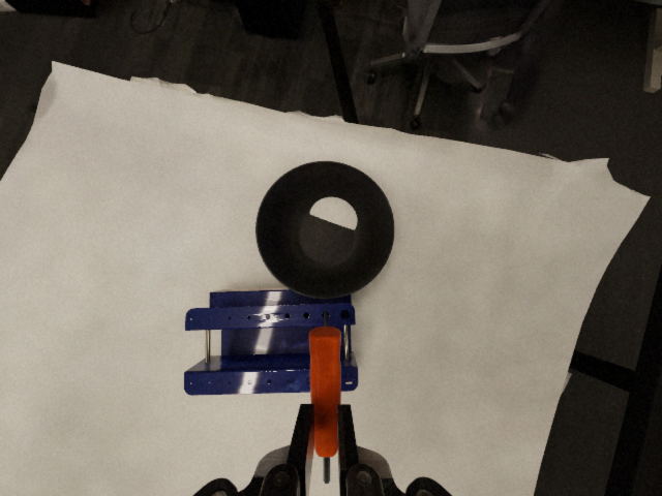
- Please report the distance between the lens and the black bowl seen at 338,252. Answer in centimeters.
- Estimated at 32.1 centimeters.
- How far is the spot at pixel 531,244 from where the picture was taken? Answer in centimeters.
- It's roughly 30.1 centimeters from the lens.
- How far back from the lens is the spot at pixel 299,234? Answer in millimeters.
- Somewhere near 324 millimeters.
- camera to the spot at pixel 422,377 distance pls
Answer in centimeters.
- Somewhere near 30.7 centimeters.
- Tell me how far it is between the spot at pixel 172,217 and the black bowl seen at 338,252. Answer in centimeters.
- roughly 26.5 centimeters
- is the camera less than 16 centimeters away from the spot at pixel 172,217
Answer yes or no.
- No.
